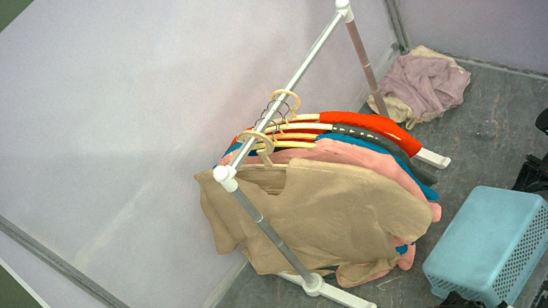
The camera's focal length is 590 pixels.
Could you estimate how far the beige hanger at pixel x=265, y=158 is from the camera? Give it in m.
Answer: Around 1.25 m.
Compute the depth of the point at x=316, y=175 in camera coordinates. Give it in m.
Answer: Estimated at 1.23 m.
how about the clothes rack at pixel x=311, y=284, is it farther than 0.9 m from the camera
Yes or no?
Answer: yes
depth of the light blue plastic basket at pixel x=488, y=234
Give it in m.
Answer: It's about 1.33 m away.
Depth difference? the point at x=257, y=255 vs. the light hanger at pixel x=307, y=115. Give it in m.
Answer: About 0.25 m.
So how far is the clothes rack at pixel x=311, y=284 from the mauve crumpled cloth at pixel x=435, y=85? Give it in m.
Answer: Just about 0.70 m.
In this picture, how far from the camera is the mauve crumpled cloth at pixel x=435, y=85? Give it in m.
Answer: It's roughly 1.74 m from the lens.
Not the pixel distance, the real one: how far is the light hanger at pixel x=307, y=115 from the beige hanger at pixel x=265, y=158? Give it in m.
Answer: approx 0.13 m
